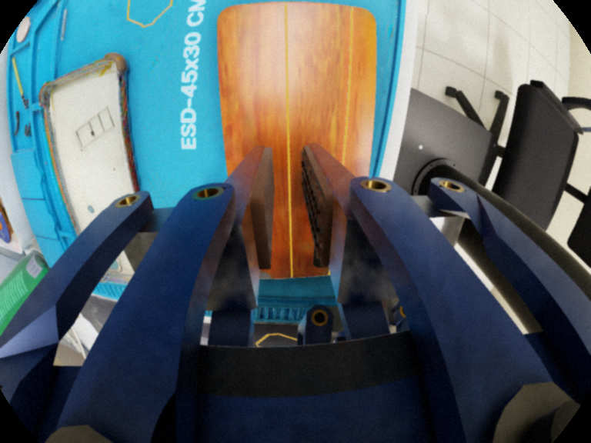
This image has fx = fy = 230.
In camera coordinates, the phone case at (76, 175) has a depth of 112 mm.
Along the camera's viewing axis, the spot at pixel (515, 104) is 433 mm out.
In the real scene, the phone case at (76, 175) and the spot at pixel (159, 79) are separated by 95 mm, point to point.
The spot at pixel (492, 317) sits 15 mm from the camera.
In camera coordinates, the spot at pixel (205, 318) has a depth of 196 mm.
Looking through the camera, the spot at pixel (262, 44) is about 85 mm away.
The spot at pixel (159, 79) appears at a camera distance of 96 mm.
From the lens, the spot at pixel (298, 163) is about 117 mm away.
